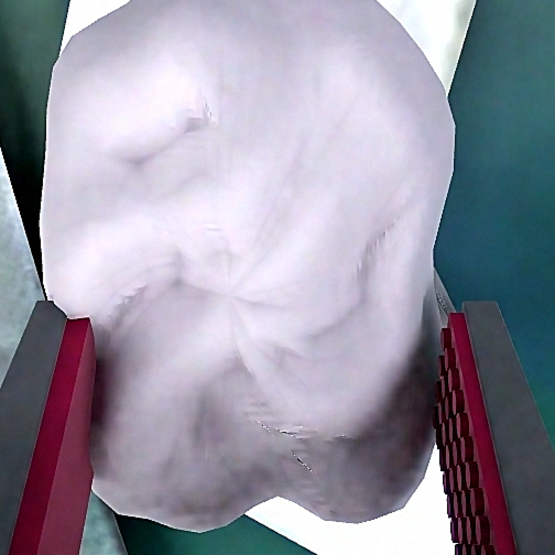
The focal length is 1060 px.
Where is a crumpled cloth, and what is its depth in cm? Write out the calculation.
Position in the image: (276, 184)
Opposite edges: (40, 236), (432, 255)
Apparent size = √((432 - 40)² + (255 - 236)²) = 392 px
Actual size ≈ 5.5 cm
Distance = focal length · actual size / apparent size = 1060 · 5.5 / 392 = 14.9 cm
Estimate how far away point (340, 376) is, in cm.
13.8
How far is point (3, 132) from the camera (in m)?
0.20
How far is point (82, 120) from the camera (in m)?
0.15
